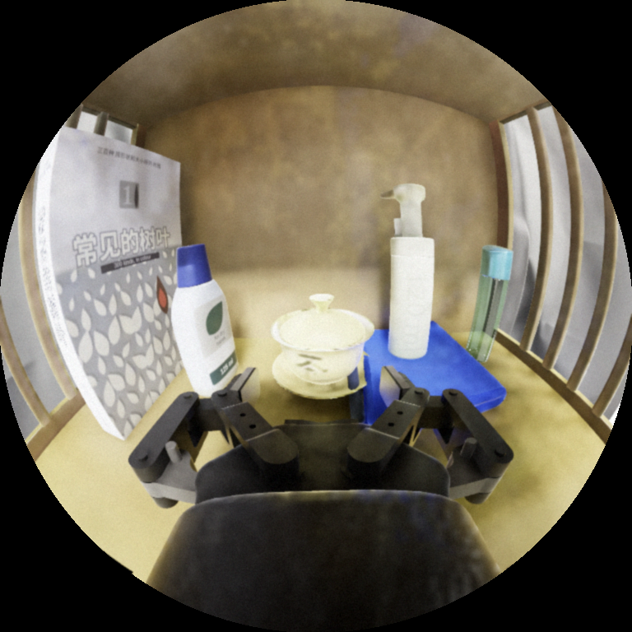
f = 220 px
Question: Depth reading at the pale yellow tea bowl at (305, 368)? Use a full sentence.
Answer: In camera coordinates, the pale yellow tea bowl at (305, 368) has a depth of 165mm.

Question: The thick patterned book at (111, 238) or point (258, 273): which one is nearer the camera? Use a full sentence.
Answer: Of the thick patterned book at (111, 238) and point (258, 273), the shallower in depth is the thick patterned book at (111, 238).

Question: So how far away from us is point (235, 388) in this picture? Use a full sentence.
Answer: Measured from the camera, point (235, 388) is 110mm away.

